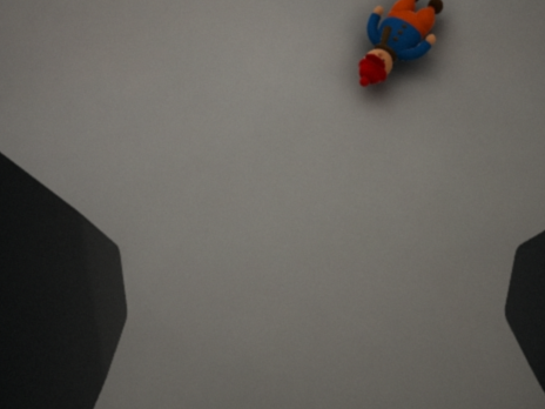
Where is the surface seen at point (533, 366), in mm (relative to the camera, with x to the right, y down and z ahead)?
(33, 21, 83)

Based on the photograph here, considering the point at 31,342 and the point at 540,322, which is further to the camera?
the point at 540,322

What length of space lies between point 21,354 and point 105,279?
0.96 inches

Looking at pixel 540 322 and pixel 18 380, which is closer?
pixel 18 380

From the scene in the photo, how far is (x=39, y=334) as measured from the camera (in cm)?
6.2

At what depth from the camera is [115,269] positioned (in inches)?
3.44

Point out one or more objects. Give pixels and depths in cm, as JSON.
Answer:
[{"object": "toy man", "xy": [394, 39], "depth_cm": 21.7}]

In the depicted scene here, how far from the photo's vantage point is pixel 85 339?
0.244 ft

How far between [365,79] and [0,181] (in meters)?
0.173

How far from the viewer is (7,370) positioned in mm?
56

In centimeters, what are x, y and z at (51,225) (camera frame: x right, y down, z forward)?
(-2.2, 0.2, 6.4)

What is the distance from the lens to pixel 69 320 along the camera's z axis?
70 mm

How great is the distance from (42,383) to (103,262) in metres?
0.021

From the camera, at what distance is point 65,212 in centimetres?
6.7

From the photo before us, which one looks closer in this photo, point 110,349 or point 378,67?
point 110,349

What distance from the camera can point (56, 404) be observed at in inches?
2.62

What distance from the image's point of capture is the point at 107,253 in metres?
0.083
